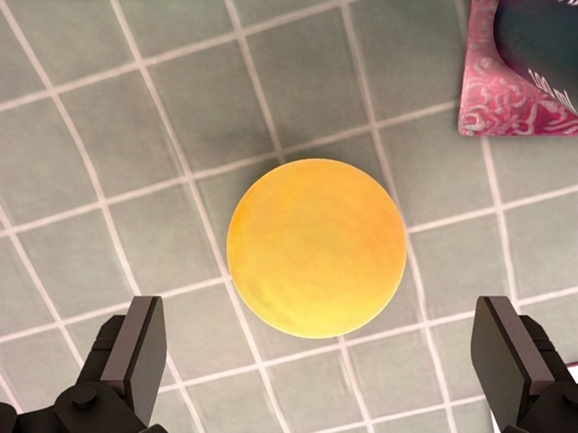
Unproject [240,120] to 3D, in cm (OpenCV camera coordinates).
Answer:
(-1.8, -3.6, 24.2)

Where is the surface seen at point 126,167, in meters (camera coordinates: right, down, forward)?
(-0.063, -0.019, 0.250)

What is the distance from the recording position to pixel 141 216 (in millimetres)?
259

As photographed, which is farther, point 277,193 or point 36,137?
point 36,137

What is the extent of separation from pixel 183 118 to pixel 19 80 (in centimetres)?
6.1

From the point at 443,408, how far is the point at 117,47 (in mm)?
213

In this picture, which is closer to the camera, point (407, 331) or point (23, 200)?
point (23, 200)

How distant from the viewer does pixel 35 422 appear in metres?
0.134

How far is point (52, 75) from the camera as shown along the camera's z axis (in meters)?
0.234

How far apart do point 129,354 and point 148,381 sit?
1.3 cm

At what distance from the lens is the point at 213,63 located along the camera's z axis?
0.233 metres

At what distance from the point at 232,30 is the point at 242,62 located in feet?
0.039

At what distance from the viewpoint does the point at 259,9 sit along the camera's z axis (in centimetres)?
22.4

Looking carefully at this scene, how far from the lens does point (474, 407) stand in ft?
0.985

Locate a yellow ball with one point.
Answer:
(297, 269)

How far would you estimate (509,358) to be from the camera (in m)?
0.149

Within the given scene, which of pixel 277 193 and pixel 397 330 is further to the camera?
pixel 397 330

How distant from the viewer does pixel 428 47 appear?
9.02 inches
